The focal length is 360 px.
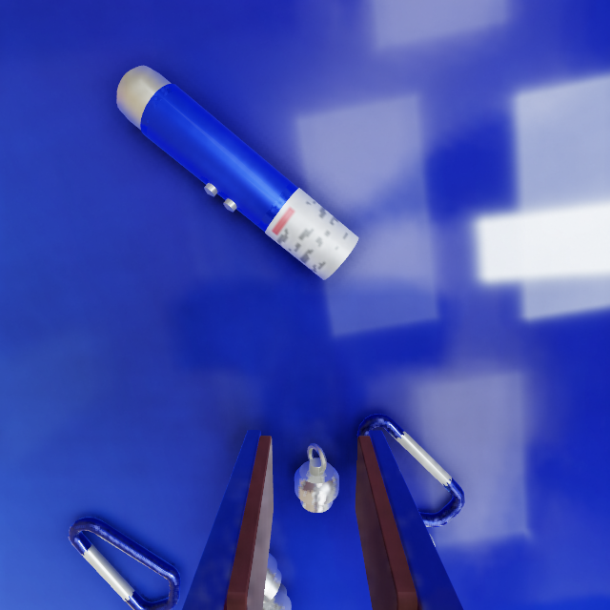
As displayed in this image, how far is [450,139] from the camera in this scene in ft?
0.291

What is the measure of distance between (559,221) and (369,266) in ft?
0.167

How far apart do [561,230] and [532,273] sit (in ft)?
0.042

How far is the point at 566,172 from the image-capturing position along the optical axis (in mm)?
90

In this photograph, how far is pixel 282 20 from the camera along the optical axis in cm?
8.3

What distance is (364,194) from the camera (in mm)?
92

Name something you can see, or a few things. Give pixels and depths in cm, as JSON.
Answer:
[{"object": "blue carabiner clip", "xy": [129, 593], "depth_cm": 12.0}, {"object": "blue pen light", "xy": [135, 91], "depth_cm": 7.4}, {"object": "silver end cap", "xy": [316, 481], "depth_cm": 10.0}]

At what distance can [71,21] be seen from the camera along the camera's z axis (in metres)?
0.083

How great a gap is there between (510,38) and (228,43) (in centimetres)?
6.6

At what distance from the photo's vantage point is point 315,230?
81mm

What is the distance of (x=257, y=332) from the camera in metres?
0.101

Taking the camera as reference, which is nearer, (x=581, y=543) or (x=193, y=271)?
(x=193, y=271)

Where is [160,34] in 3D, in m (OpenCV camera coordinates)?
(-0.034, -0.063, 0.084)

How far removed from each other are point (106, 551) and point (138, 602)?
0.021 metres

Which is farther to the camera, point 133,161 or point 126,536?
point 126,536

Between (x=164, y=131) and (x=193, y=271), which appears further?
(x=193, y=271)

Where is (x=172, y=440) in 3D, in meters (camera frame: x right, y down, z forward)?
(-0.041, 0.042, 0.110)

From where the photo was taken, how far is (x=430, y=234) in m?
0.094
